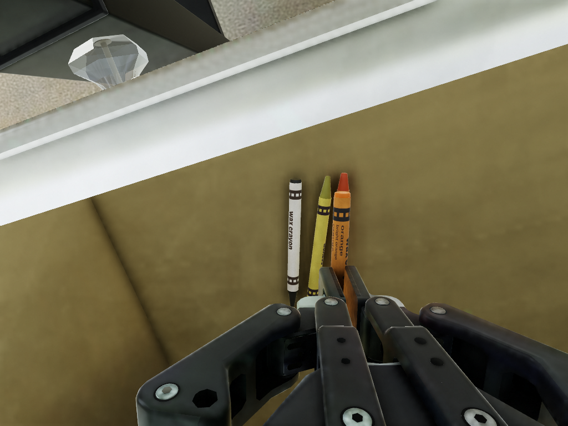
<question>Which object has the greater depth, the surface at <71, 229> or the orange crayon seen at <339, 237>?</question>
<answer>Of the pair the surface at <71, 229> and the orange crayon seen at <339, 237>, the one farther out is the surface at <71, 229>.</answer>
<question>Checking: how far is the white wrapped crayon seen at <293, 217> from the yellow crayon seen at <312, 283>? Use centimeters.</question>
<answer>The estimated distance from the yellow crayon seen at <312, 283> to the white wrapped crayon seen at <293, 217> is 4.9 centimetres.</answer>
<question>I'd like to know the distance between the orange crayon seen at <339, 237> and the surface at <71, 229>. Use centimeters.</question>
<answer>As the crow flies, the orange crayon seen at <339, 237> to the surface at <71, 229> is 17.0 centimetres.</answer>
<question>the depth at the white wrapped crayon seen at <293, 217>? Use centimeters.</question>
<answer>Measured from the camera, the white wrapped crayon seen at <293, 217> is 21.9 centimetres away.</answer>
